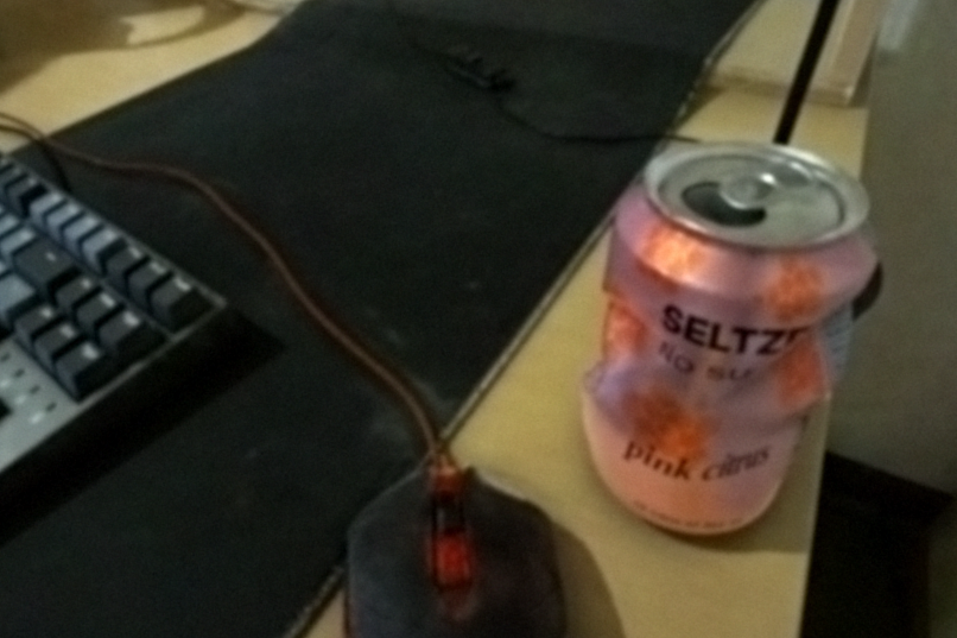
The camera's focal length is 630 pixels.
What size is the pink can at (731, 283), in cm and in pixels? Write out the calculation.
Physical size ≈ 12.4 cm
Opposite edges: (657, 523), (776, 143)
Apparent size = √((776 - 657)² + (523 - 143)²) = 398 px
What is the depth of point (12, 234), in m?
0.308
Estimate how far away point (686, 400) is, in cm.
17.2
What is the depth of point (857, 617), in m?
0.927
